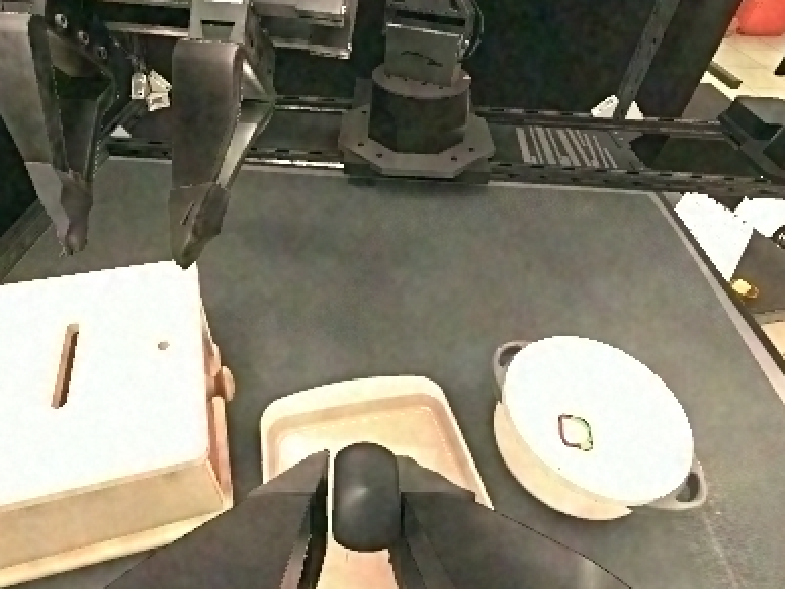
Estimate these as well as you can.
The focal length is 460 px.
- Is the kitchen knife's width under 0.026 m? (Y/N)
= Y
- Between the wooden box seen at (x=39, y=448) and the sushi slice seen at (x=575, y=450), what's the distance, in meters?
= 0.332
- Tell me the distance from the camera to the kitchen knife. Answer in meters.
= 0.079
